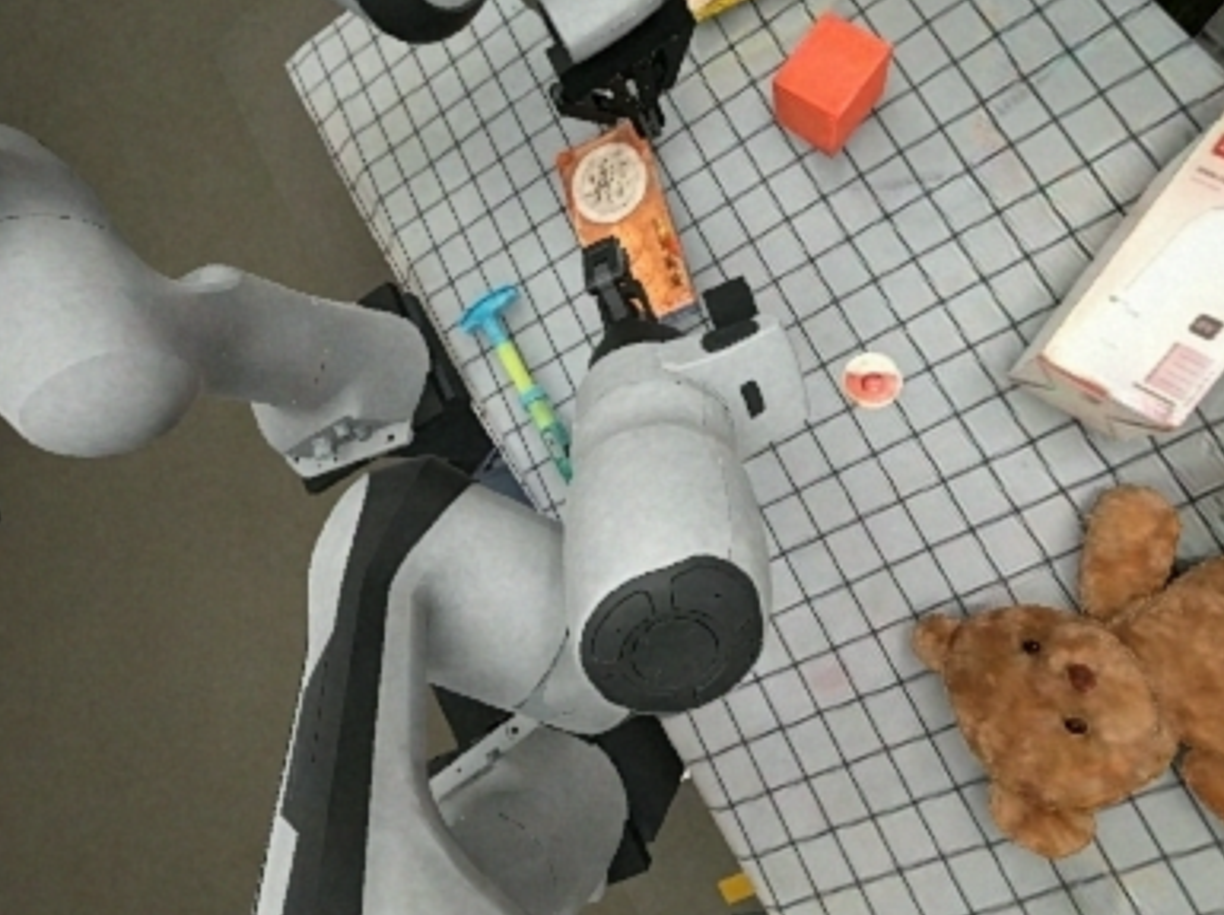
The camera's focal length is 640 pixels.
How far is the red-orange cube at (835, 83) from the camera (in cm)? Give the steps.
Real size: about 8.8 cm
Opposite edges: (795, 53), (870, 110)
Size in the image = sqrt((870 - 795)^2 + (110 - 53)^2) = 94 px
Distance = focal length * real size / size in the image = 640 * 8.8 / 94 = 59.9 cm
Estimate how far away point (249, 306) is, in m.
0.501
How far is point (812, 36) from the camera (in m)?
0.550
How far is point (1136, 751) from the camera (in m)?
0.436
